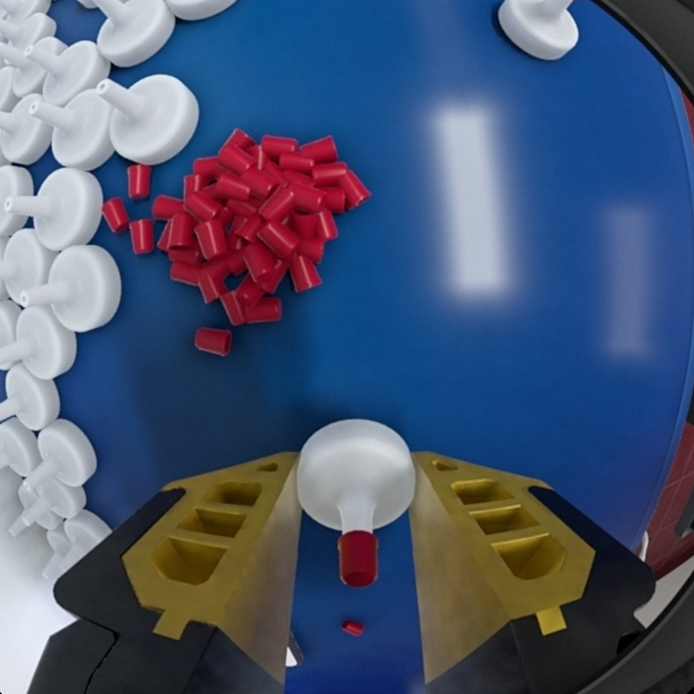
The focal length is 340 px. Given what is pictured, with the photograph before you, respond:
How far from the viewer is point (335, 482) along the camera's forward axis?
0.266 feet

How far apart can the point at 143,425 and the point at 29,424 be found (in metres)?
0.07

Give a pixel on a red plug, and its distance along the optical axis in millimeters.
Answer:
[350, 543], 62 millimeters

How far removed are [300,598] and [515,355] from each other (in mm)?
161

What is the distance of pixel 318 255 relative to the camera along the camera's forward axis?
0.10 m

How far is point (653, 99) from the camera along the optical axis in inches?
3.35

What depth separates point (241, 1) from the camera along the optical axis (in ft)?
0.26

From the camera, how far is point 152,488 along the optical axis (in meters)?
0.13

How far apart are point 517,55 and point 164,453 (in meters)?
0.21

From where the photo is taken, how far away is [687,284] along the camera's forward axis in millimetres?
108

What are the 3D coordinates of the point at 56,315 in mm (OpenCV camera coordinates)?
(-111, -10, 98)

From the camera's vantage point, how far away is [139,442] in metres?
0.12

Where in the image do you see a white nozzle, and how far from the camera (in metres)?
(372,492), 0.079 metres

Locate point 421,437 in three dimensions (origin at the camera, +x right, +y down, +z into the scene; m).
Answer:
(0.028, 0.034, 0.123)

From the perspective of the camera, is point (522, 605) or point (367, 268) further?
point (367, 268)

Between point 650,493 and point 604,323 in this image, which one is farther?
point 650,493

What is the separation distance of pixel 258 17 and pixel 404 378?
14.6 cm

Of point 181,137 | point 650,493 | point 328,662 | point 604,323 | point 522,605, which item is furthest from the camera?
point 328,662

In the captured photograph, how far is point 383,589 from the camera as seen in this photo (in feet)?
0.48
